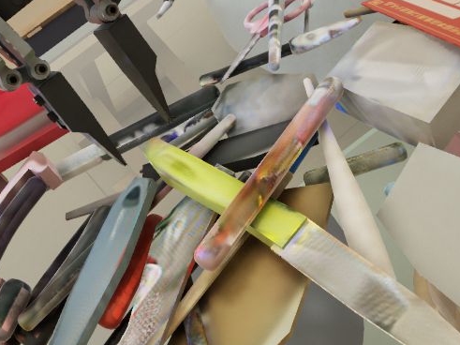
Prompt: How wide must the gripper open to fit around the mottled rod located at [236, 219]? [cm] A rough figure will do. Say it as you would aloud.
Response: One centimetre

